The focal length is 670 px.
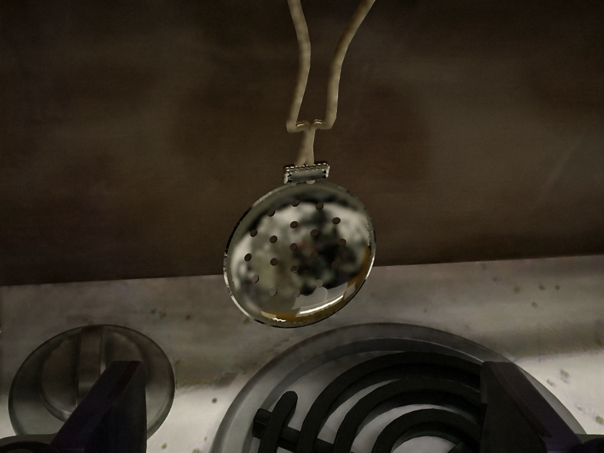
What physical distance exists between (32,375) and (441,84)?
0.172 m

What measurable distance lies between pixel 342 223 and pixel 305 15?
0.065 metres

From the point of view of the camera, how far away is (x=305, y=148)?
0.543 feet

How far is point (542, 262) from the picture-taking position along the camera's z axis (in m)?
0.306

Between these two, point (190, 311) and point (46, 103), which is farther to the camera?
point (190, 311)

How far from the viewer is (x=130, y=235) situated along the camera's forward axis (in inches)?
9.99

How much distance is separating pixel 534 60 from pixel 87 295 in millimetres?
187

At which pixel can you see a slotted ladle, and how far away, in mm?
(347, 207), 187 mm

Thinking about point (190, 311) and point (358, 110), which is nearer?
point (358, 110)

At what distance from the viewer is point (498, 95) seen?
0.237m

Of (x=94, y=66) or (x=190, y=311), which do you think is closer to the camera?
(x=94, y=66)

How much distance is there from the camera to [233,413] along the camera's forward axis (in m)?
0.220

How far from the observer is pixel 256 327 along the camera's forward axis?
261 mm

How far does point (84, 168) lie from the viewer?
22.9 cm

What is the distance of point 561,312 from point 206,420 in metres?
0.156

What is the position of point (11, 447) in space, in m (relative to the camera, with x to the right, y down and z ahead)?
(-0.040, 0.030, 0.092)

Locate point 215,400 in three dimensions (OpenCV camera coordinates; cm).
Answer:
(-3.0, 6.1, 23.5)

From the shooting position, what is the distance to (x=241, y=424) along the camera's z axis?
21.7 centimetres
